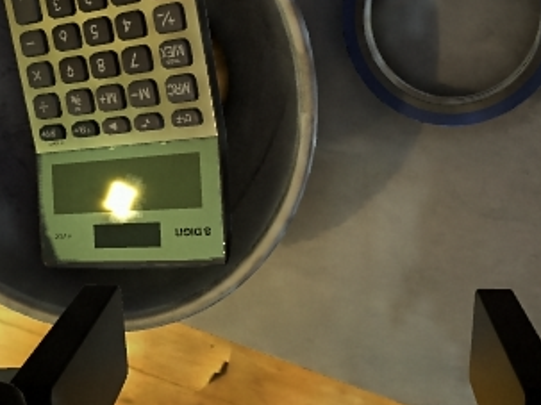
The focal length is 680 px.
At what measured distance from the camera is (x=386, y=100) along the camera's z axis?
296 mm

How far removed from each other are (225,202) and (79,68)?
0.087m

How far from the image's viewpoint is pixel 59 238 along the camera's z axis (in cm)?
31.6

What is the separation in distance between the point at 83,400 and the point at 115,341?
1.9 centimetres

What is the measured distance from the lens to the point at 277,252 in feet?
1.178

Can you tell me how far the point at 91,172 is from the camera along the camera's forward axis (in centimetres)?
30.6

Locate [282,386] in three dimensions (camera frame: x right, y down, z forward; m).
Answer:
(0.025, 0.339, 1.291)

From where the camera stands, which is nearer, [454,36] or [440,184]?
[454,36]

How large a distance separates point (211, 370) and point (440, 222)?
3.464ft

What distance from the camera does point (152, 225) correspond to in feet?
0.957

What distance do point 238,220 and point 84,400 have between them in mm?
195

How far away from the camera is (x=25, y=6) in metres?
0.299

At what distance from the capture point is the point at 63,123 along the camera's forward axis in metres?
0.309

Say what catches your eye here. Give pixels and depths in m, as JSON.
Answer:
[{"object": "calculator", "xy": [166, 163], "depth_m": 0.287}]

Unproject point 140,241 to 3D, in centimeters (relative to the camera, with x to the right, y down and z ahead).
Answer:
(-5.5, 1.6, 29.5)

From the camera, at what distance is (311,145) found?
0.817 feet
